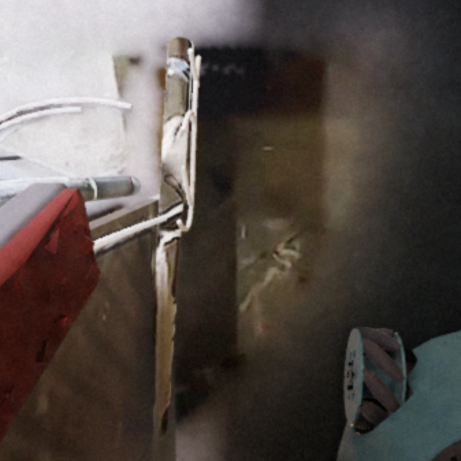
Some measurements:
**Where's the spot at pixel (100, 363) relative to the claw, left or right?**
Left.

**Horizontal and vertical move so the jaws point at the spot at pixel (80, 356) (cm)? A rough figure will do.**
Left by 17 centimeters, then down by 25 centimeters.

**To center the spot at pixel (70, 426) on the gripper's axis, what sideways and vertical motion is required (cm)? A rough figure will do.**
Left by 18 centimeters, then down by 29 centimeters.

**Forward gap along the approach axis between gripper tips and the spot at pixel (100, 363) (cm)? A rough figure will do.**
28 centimeters.

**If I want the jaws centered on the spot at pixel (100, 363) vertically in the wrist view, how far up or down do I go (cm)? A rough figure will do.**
Down by 29 centimeters.

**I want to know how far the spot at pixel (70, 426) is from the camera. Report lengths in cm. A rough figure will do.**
39 centimeters.

